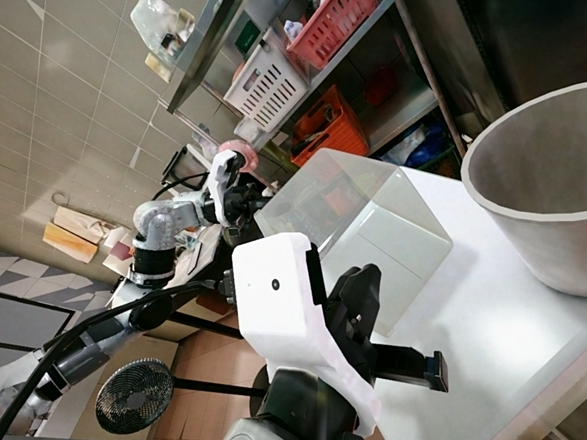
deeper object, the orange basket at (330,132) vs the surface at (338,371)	the orange basket at (330,132)
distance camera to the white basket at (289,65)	72.8 centimetres
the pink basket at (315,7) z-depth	75.2 centimetres
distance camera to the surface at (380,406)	11.1 centimetres
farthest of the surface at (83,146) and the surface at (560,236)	the surface at (83,146)
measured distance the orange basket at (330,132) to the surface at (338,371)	90.3 centimetres
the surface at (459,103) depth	109.3 centimetres
